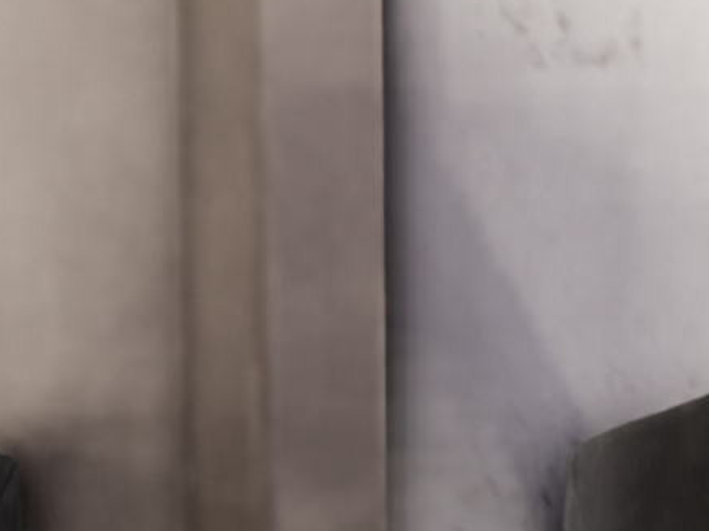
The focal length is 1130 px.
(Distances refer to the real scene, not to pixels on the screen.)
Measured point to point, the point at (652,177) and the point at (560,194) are 0.9 centimetres apart.
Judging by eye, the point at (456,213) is 10.7 centimetres from the camera.
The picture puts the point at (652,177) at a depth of 10.7 centimetres.
